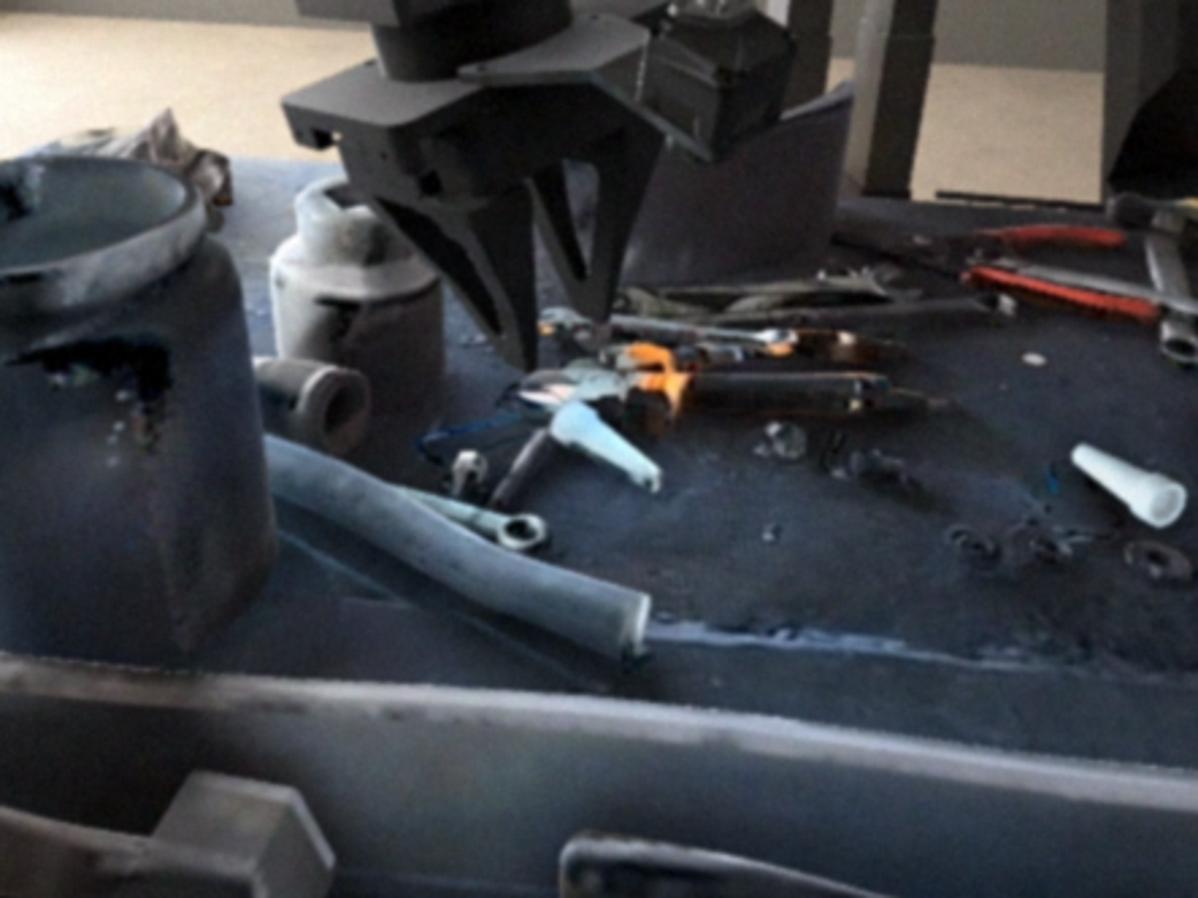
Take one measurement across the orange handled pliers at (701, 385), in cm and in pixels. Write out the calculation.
Physical span ≈ 13.2 cm
Opposite edges: (514, 399), (862, 374)
Span in pixels = √((862 − 514)² + (399 − 374)²) = 349 px
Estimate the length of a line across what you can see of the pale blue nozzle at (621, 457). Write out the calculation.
Physical span ≈ 4.5 cm
Opposite edges: (557, 414), (662, 484)
Span in pixels = √((662 − 557)² + (484 − 414)²) = 126 px
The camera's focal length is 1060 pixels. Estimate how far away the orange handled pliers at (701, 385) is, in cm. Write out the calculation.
Distance = focal length × physical span / span in pixels = 1060 × 13.2 / 349 = 40.1 cm
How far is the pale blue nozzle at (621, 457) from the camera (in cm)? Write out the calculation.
Distance = focal length × physical span / span in pixels = 1060 × 4.5 / 126 = 37.9 cm
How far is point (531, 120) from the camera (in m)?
0.281
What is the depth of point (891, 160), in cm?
99.1
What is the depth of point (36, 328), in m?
0.230
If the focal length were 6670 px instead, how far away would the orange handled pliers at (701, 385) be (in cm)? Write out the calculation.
Distance = focal length × physical span / span in pixels = 6670 × 13.2 / 349 = 252.3 cm
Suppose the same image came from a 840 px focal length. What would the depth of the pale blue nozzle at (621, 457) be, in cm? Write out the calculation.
Distance = focal length × physical span / span in pixels = 840 × 4.5 / 126 = 30.0 cm
